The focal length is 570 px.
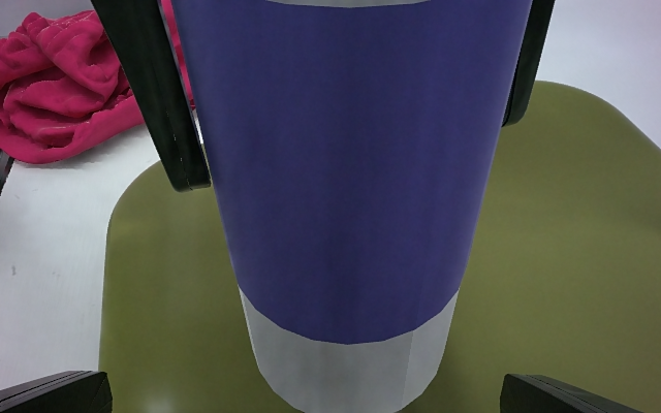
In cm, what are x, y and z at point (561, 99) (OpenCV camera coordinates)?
(11.2, -5.2, 27.4)

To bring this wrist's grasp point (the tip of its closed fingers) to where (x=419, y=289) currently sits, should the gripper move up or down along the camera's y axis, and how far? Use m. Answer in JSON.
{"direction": "up", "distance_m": 0.021}

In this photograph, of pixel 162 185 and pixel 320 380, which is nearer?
pixel 320 380

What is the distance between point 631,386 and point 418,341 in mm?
100

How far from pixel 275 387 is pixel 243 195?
0.07 meters

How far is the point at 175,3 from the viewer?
7.1 cm

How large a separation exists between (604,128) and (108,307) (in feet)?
0.73

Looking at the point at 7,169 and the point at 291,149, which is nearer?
the point at 291,149

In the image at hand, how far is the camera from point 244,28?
6.3 centimetres

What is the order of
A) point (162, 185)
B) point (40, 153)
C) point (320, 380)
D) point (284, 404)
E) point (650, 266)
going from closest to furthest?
point (320, 380) → point (284, 404) → point (650, 266) → point (162, 185) → point (40, 153)

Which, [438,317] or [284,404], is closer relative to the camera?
[438,317]

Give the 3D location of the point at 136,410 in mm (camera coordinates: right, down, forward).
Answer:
(-61, 64, 178)

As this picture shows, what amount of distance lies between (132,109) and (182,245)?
331 millimetres

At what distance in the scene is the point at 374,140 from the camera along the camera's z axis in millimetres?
70

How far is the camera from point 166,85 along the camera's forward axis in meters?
0.08

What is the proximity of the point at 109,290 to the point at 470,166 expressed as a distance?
17.3 centimetres

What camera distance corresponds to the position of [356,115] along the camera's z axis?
67 mm

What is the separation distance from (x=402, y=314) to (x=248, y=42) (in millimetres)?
57

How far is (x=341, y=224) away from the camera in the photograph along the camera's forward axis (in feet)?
0.27

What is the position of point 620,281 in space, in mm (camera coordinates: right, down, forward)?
(102, 26, 199)

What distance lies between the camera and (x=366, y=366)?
0.11 m

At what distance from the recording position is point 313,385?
4.71 inches

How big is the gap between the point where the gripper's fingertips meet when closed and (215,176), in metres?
0.05

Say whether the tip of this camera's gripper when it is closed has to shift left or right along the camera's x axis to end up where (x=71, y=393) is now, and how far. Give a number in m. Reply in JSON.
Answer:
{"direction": "left", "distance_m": 0.045}

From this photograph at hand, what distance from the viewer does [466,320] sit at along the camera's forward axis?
0.631 feet

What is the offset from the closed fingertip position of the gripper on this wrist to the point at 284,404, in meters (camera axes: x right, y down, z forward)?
(-0.008, 0.026, 0.052)

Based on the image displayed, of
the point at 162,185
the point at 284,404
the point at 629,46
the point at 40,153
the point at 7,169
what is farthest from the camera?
the point at 629,46
